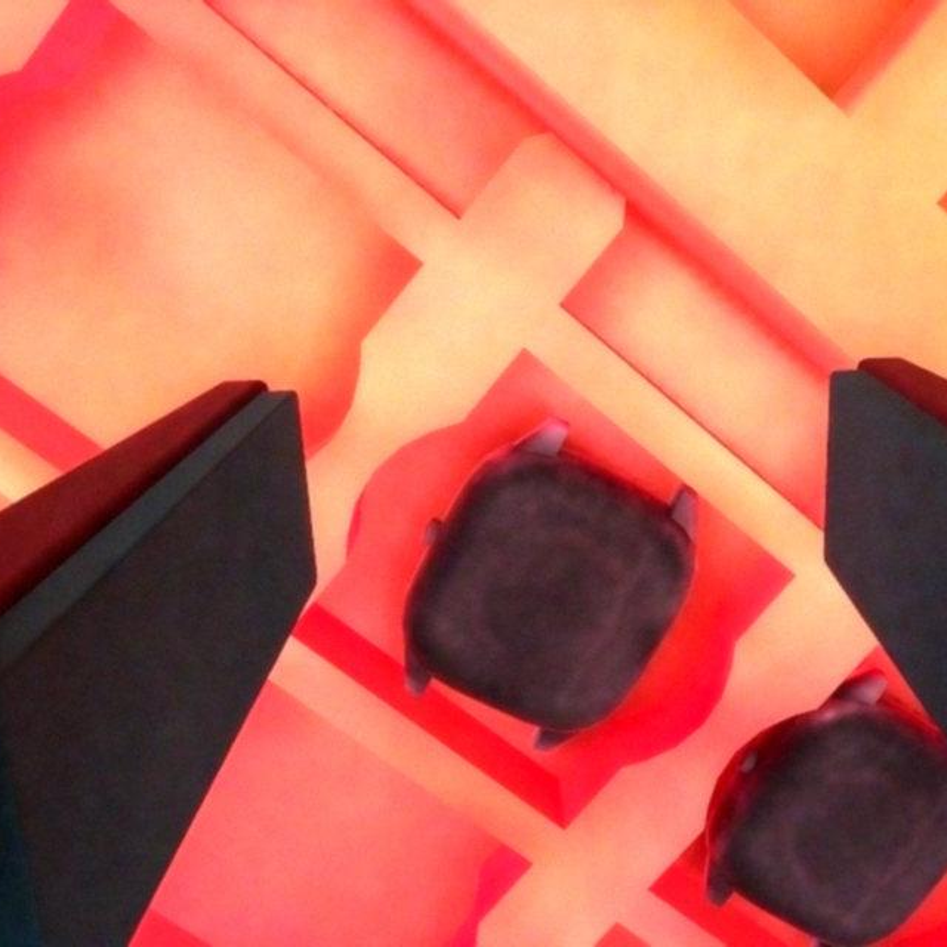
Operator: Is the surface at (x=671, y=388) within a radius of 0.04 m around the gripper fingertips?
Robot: No
